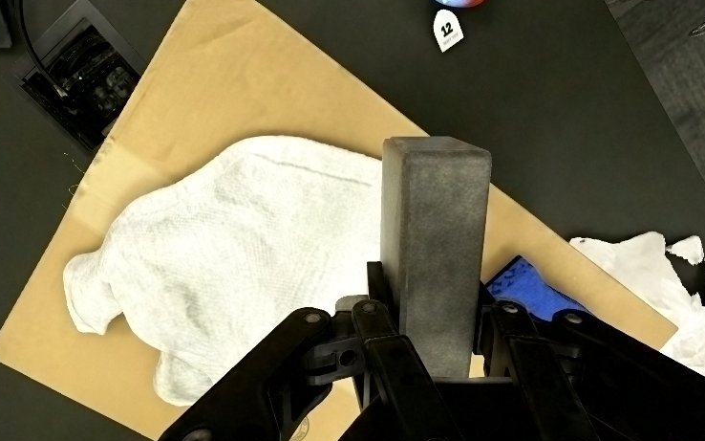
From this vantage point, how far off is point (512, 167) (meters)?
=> 0.538 meters
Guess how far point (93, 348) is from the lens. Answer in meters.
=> 0.323 meters
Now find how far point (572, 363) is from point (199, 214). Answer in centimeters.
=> 22.8 centimeters
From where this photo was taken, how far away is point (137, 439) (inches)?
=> 26.5 inches
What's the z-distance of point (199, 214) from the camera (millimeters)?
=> 258 millimeters
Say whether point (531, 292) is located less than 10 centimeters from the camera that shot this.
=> no
